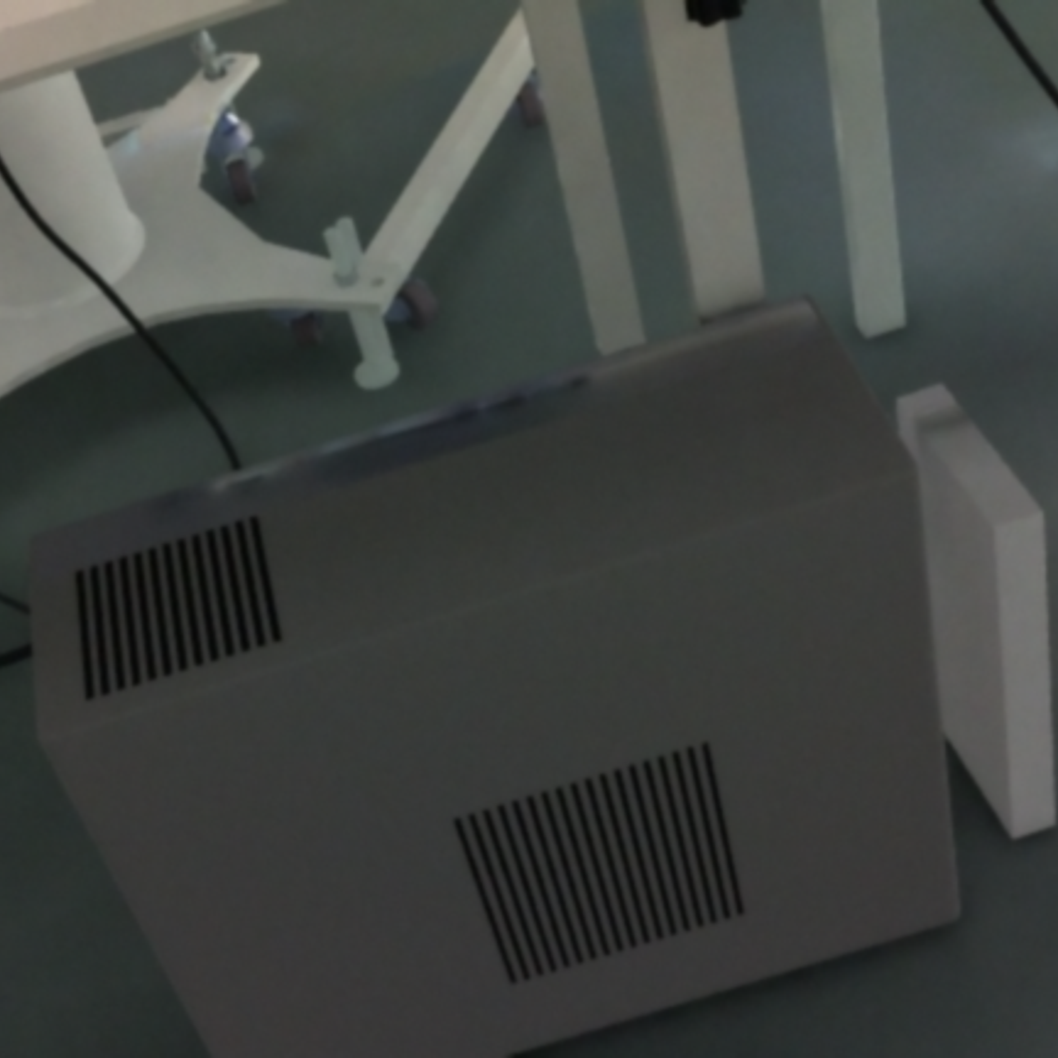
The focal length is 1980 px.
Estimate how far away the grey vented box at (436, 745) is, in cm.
112.8
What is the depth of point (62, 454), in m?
1.98
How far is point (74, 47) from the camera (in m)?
0.97
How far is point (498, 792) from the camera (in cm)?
116.3
